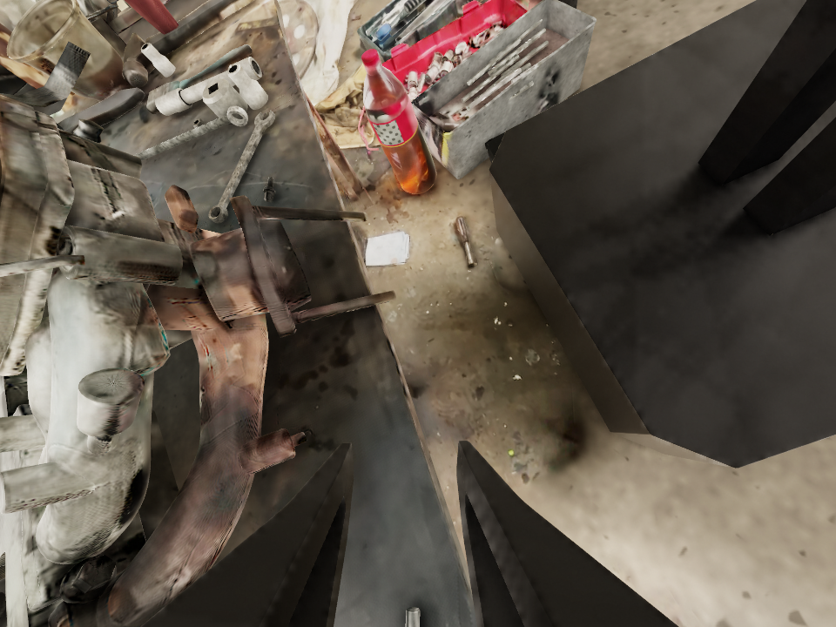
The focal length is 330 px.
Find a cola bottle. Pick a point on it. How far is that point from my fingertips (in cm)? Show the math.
Where the fingertips would meet: at (405, 458), depth ≈ 10.5 cm
Cola bottle: at (401, 134), depth ≈ 73.6 cm
Ahead = object depth - fingertip depth = 73.6 - 10.5 = 63.1 cm
Right of the fingertips ≈ -3.7 cm
Down from the fingertips ≈ -44.3 cm
Total distance = sqrt(ahead^2 + right^2 + down^2) = sqrt(63.1^2 + (-3.7)^2 + (-44.3)^2) = 77.2 cm
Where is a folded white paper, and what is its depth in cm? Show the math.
Position in the image: (388, 250)
Edges: (364, 252), (409, 245)
Span in pixels = sqrt((409 - 364)^2 + (252 - 245)^2) = 46 px
Actual span ≈ 12.4 cm
Distance from the camera = focal length * actual span / span in pixels = 330 * 12.4 / 46 = 89.0 cm
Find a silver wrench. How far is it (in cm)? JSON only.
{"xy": [226, 195], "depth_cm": 35.3}
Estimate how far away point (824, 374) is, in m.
0.38
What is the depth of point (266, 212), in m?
0.23
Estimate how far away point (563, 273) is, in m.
0.50
